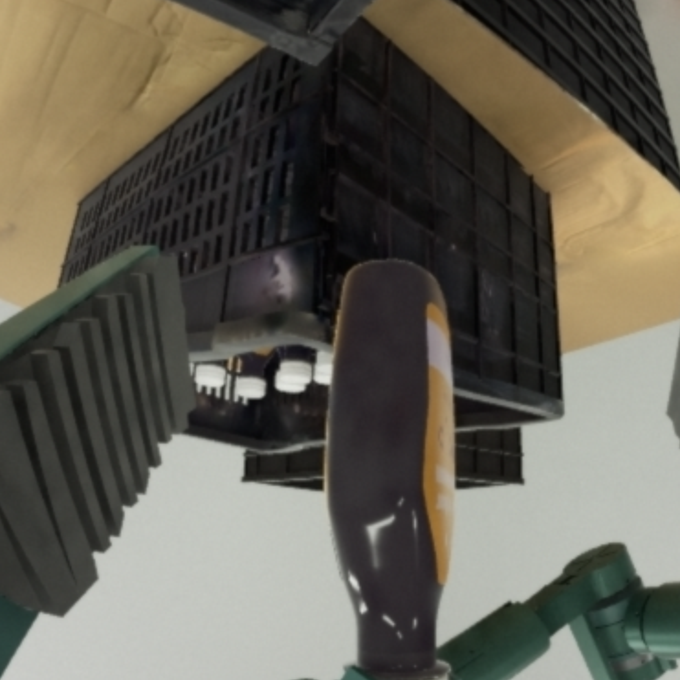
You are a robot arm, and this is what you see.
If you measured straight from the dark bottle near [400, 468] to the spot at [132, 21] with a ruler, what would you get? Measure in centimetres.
44.4 centimetres
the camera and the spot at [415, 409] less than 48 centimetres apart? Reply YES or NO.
YES
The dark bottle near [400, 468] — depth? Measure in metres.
0.189 metres
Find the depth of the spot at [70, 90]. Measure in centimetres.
53.7 centimetres
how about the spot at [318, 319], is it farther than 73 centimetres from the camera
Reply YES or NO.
NO
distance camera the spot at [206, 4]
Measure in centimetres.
23.3 centimetres
